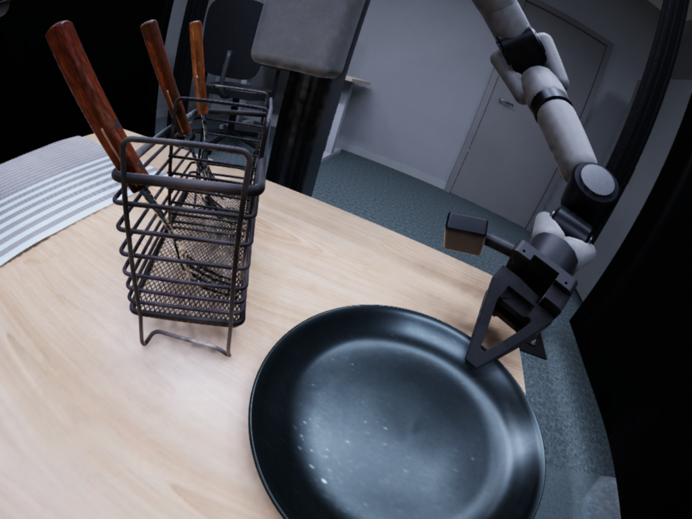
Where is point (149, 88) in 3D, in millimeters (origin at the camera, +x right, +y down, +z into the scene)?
(-1029, -892, 1297)

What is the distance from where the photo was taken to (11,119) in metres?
0.650

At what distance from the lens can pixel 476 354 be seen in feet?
0.813

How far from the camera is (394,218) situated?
2017 millimetres

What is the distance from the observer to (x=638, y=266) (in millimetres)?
896

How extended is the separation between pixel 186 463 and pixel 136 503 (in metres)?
0.040

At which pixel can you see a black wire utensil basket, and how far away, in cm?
(239,188), 14.4 cm

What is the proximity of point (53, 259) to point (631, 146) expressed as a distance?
155.3 centimetres

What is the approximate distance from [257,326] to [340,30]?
48.2 cm

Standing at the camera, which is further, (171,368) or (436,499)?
(171,368)

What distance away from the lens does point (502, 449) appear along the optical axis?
19.2 cm

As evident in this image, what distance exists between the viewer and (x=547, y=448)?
85.0cm

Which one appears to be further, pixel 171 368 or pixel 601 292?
pixel 601 292

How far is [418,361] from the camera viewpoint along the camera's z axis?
0.252 m

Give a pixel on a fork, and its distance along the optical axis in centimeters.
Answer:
(69,40), 7.6 centimeters

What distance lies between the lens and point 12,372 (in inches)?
4.95

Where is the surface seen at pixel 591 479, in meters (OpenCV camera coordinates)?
(0.908, 0.813, 0.741)

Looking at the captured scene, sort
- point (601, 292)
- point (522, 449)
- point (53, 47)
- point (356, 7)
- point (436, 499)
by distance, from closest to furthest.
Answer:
point (53, 47) → point (436, 499) → point (522, 449) → point (356, 7) → point (601, 292)

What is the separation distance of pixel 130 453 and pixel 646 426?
4.014 feet
